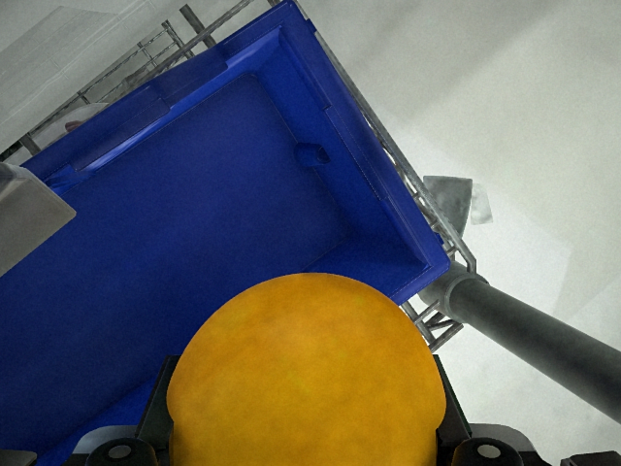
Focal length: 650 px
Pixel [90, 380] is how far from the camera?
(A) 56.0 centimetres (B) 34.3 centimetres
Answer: (B) 34.3 centimetres
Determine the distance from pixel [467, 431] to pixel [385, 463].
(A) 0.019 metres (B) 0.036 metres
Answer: (A) 0.019 metres
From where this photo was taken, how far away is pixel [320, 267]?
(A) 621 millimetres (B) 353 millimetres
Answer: (B) 353 millimetres
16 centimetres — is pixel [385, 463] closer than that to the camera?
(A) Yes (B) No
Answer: (A) Yes
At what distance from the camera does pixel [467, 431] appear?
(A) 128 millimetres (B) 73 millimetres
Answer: (A) 128 millimetres
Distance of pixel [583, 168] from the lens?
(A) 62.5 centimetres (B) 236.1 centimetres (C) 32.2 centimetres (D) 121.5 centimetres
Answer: (D) 121.5 centimetres
